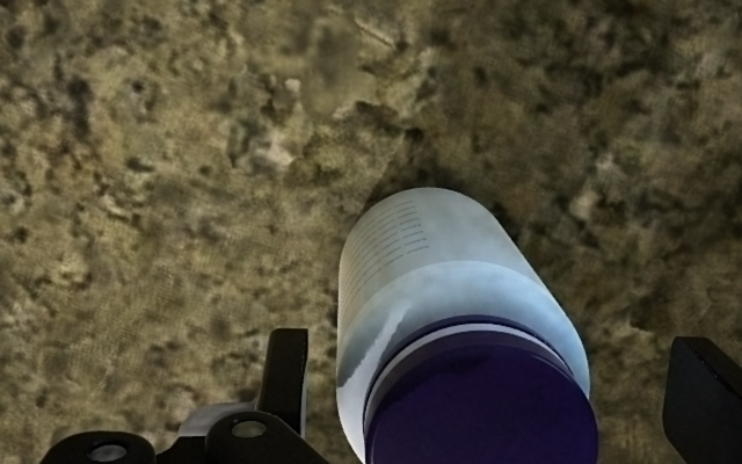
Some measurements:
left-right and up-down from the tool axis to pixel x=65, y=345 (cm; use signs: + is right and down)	-11.2, 2.4
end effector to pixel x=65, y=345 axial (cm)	6.7
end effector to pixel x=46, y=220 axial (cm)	6.7
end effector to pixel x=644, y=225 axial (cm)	6.6
